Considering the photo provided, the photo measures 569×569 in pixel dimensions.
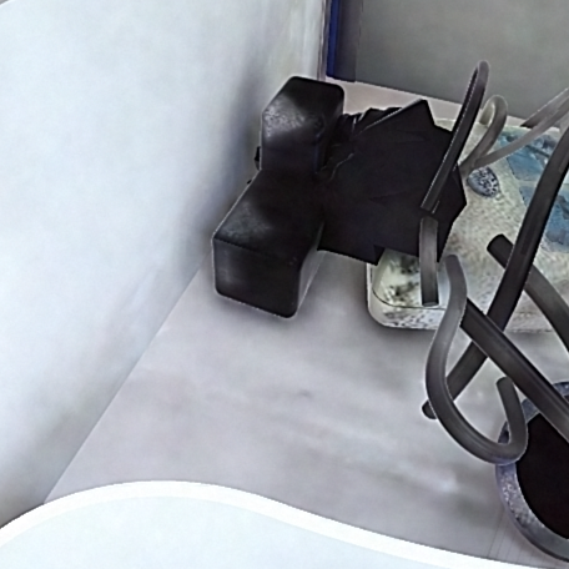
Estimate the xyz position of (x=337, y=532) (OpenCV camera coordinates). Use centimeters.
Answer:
(1.0, 4.4, 8.8)

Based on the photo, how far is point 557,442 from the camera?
6.32 inches

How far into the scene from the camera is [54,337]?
0.121 m

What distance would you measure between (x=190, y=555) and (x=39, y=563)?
0.086ft

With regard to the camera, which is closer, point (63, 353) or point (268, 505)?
point (268, 505)

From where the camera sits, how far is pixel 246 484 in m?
0.150

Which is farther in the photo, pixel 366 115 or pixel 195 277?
pixel 195 277

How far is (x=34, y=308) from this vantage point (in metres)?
0.110

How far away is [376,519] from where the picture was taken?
0.144m

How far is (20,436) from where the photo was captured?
0.390 feet

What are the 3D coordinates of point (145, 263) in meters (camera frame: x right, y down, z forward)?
(-0.041, -0.005, 0.157)

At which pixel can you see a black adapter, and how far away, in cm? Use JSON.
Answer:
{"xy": [292, 218], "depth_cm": 17.9}

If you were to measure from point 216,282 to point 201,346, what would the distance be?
0.023 metres

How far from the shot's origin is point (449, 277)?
0.131 m

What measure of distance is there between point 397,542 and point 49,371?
0.088m

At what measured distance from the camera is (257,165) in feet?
0.750

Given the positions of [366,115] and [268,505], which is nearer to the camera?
[268,505]

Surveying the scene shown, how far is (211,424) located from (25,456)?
0.057 meters
